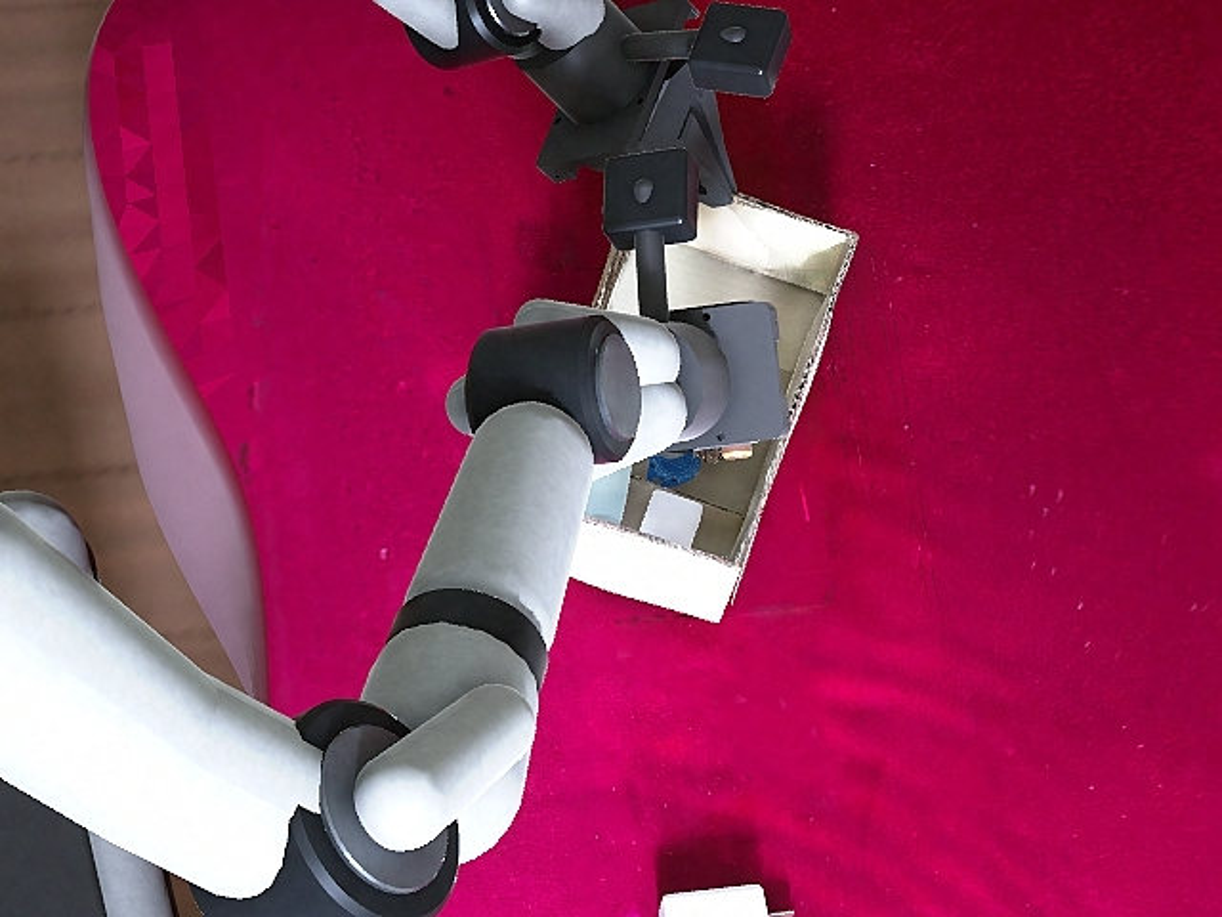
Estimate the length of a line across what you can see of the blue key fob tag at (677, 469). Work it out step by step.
True span ~ 2.8 cm
Opposite edges: (647, 473), (700, 467)
Span in the image = sqrt((700 - 647)**2 + (473 - 467)**2) = 53 px
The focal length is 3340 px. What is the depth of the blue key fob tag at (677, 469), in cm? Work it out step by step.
Depth = focal length * true span / span in the image = 3340 * 2.8 / 53 = 176.5 cm
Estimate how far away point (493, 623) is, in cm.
129.8
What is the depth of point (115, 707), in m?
1.125
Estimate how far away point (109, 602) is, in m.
1.138
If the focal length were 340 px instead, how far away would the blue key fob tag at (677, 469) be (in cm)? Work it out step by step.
Depth = focal length * true span / span in the image = 340 * 2.8 / 53 = 18.0 cm
